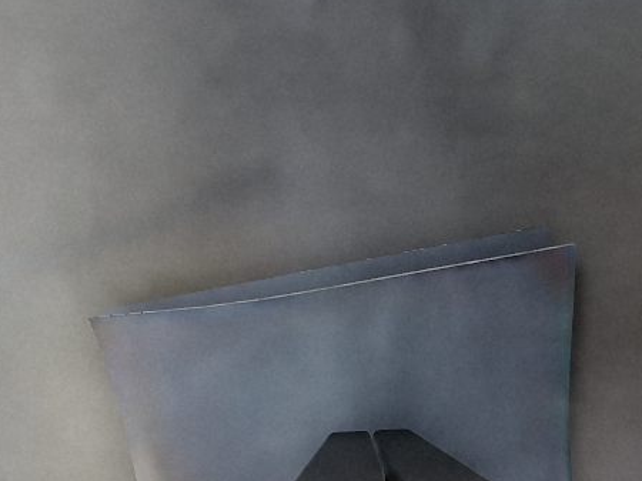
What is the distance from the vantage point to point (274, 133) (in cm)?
11.1

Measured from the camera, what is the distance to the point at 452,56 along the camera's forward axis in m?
0.11

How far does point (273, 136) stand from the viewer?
0.11 meters

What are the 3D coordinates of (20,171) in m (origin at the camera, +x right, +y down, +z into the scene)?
(-0.034, -0.008, 0.113)

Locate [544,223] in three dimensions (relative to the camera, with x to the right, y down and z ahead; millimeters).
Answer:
(25, -2, 112)

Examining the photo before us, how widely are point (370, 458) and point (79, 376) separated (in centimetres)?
4.1

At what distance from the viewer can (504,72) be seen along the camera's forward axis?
4.27 inches

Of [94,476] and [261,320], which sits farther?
[94,476]

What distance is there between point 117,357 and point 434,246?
0.123 feet

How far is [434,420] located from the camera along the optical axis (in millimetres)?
107

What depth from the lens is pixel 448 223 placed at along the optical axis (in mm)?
112

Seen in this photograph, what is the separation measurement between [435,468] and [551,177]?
0.121ft

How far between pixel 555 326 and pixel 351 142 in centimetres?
3.0

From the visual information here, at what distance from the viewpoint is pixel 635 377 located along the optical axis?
11.5cm

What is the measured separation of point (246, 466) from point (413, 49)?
0.05m

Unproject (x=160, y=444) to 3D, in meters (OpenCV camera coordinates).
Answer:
(-0.017, 0.021, 0.103)

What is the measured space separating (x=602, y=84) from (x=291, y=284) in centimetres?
4.0

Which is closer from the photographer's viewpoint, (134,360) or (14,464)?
(134,360)

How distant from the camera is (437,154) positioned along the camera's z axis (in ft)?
0.36

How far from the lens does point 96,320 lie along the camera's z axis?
3.90 inches
